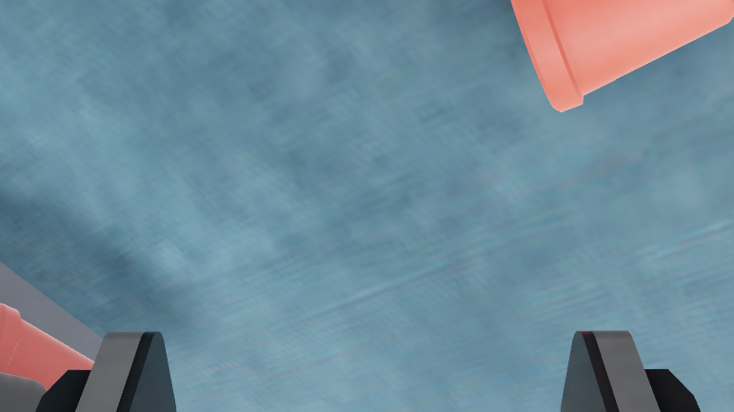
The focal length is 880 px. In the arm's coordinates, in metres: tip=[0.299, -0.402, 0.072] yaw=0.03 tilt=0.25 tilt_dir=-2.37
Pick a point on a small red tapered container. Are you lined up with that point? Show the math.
Small red tapered container: at (627, 29)
Going straight down, the gripper lands at: (446, 51)
Gap right in the picture ≈ 0.033 m
Gap up in the picture ≈ 0.023 m
Picture right, in the arm's axes = (cos(yaw), sin(yaw)) = (cos(0.03), sin(0.03)) = (1.000, 0.030)
Picture up, in the arm's axes = (-sin(yaw), cos(yaw)) = (-0.030, 1.000)
Move = gap right × picture right + gap up × picture up = 0.033 × (1.000, 0.030) + 0.023 × (-0.030, 1.000) = (0.032, 0.024) m
New position = tip + move = (0.299, -0.402) + (0.032, 0.024) = (0.331, -0.378) m
Distance to move = √(0.032² + 0.024²) = 0.040 m
Lined up (within 0.02 m)? 0.040 ≥ 0.02, so no
